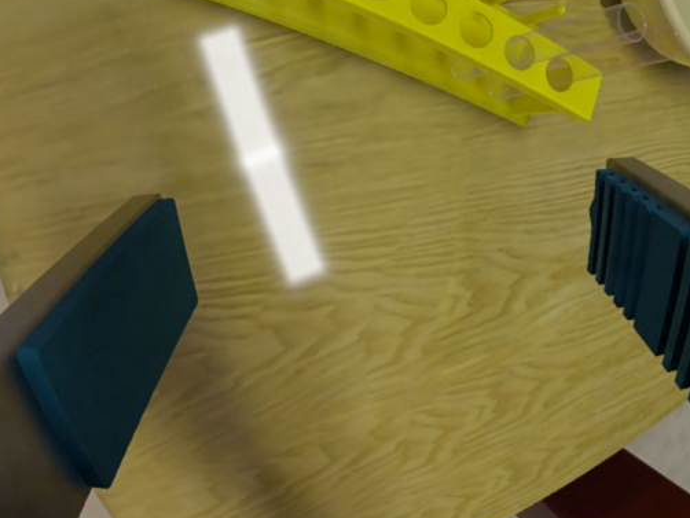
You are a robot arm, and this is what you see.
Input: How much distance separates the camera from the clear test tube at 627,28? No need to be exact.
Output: 0.20 m
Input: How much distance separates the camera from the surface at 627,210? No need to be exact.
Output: 0.07 m
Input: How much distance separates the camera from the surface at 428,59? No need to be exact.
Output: 0.34 m
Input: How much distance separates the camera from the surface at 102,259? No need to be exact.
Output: 0.06 m
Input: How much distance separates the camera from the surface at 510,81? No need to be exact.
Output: 0.28 m
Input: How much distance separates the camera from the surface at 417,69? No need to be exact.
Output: 0.34 m
